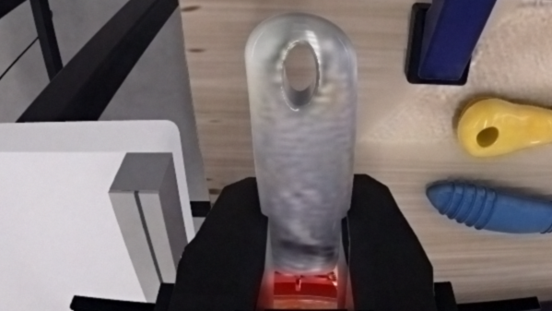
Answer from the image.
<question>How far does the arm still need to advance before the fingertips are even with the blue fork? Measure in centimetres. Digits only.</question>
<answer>6.6</answer>
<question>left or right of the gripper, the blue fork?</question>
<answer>right</answer>
